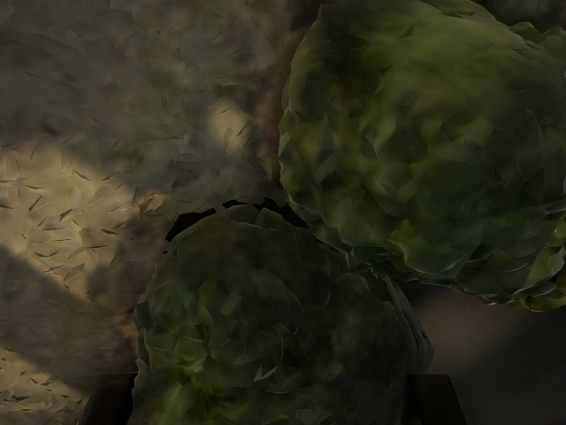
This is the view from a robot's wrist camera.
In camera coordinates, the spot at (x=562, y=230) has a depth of 7.8 cm.
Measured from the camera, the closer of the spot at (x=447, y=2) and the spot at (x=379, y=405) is the spot at (x=447, y=2).
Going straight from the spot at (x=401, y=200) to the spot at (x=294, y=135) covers 1.8 cm.
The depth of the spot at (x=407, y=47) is 6.5 cm.
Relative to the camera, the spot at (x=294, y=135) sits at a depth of 7.5 cm.
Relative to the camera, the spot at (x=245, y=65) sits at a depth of 8.0 cm.
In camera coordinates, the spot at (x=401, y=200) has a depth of 6.4 cm.
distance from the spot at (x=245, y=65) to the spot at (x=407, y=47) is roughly 2.4 cm
